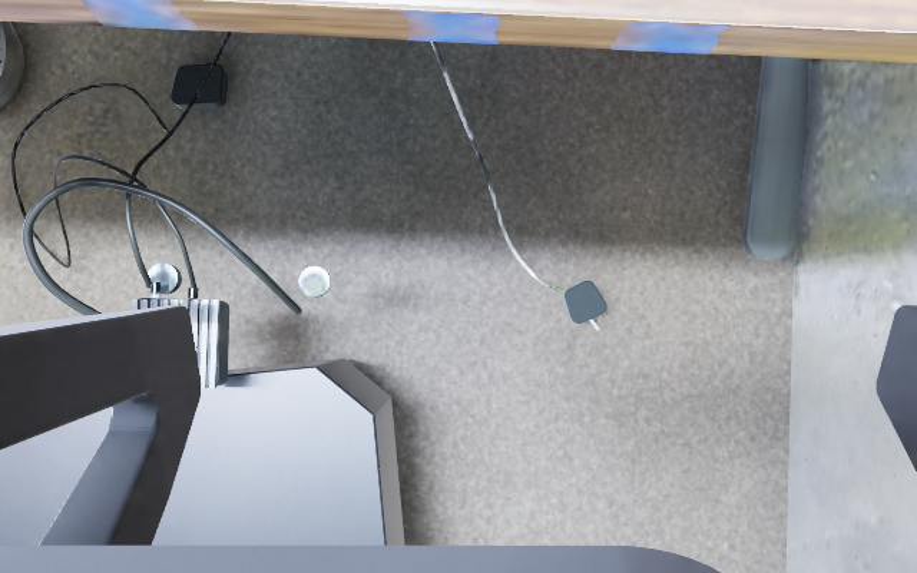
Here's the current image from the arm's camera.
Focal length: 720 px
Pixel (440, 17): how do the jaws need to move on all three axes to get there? 1.7 cm left; 3.7 cm up; 14.4 cm forward.
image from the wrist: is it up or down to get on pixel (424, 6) Up.
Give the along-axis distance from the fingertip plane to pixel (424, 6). About 14.0 cm.
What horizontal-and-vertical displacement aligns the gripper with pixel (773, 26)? 8.3 cm right; 3.5 cm up.
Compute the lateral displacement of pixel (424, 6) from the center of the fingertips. 2.2 cm left.
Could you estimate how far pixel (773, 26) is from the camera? About 21.6 cm.
